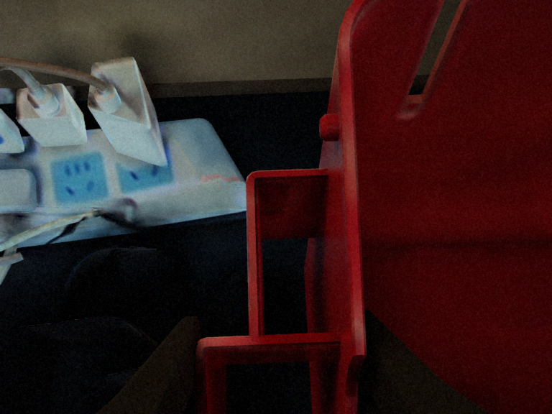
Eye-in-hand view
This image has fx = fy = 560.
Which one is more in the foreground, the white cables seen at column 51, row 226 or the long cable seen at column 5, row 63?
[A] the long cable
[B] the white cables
[A]
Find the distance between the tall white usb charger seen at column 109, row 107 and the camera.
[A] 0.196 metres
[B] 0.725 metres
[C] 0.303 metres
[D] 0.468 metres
[C]
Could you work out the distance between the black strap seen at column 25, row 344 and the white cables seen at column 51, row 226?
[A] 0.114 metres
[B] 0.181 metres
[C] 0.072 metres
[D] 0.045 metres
[C]
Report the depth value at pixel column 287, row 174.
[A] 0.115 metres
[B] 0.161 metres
[A]
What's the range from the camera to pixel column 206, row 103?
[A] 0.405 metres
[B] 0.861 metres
[A]
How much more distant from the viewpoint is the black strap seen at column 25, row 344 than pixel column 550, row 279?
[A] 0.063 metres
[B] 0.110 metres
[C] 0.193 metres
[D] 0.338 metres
[B]
